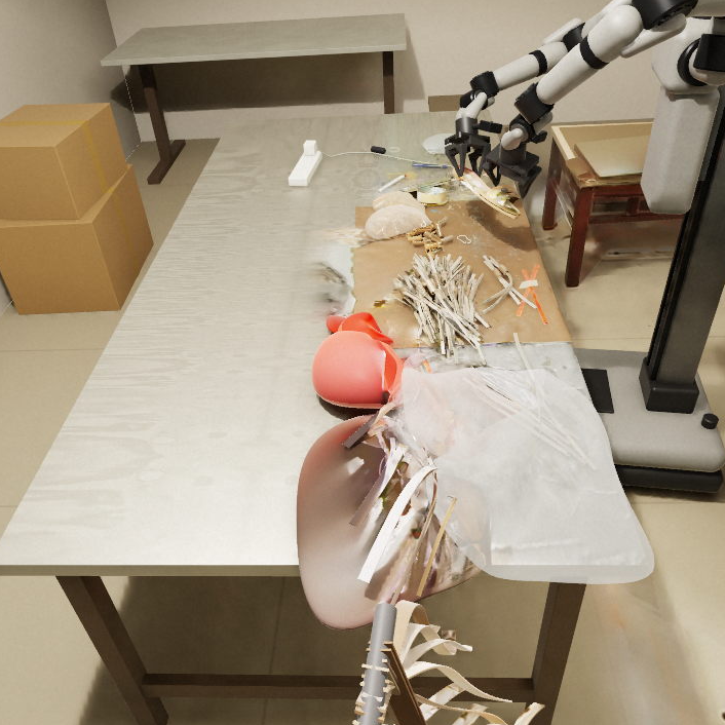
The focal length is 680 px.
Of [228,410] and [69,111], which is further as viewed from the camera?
[69,111]

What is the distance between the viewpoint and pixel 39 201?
2.647m

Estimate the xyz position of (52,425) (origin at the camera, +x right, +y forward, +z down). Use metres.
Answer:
(-1.081, 2.351, 0.220)

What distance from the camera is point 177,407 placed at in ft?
4.300

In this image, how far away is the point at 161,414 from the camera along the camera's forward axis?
1.296m

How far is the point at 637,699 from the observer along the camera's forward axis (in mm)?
1526

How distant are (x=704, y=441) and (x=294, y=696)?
127.1 centimetres

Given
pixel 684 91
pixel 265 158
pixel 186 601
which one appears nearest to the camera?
pixel 684 91

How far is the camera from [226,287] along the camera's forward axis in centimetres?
165.3

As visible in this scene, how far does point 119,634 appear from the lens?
1.290 meters

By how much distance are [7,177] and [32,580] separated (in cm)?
158.1

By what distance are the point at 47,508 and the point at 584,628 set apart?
1.263 meters

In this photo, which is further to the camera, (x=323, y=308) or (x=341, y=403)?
(x=323, y=308)

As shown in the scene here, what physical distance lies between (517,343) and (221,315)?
2.185 feet

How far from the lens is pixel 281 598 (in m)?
1.772

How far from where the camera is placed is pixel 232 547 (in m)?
1.044

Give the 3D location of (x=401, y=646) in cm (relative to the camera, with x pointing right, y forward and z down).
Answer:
(3.2, 56.5, 23.6)
